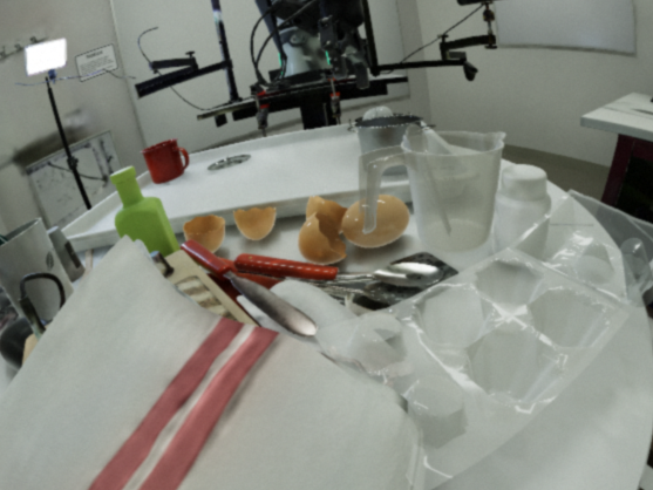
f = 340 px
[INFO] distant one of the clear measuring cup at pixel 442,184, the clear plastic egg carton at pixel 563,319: clear measuring cup
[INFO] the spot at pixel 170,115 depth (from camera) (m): 1.929
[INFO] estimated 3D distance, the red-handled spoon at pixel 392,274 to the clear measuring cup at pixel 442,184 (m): 0.076
